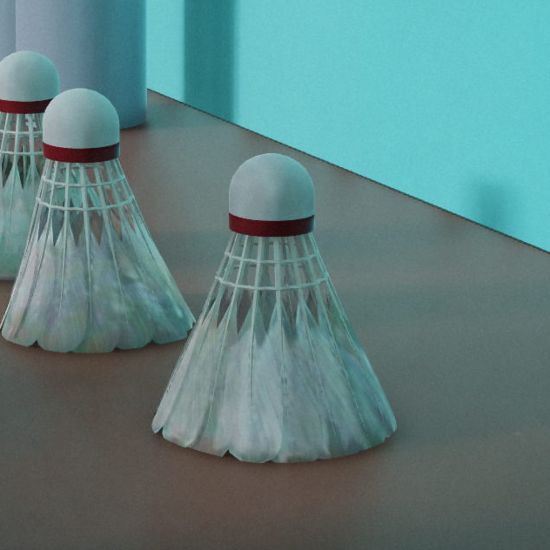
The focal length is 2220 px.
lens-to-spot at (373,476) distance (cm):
55
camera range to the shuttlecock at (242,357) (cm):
56
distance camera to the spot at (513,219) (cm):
79
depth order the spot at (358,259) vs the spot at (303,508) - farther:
spot at (358,259)
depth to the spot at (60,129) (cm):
65
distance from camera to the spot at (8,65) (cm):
73
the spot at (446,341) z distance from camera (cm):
66
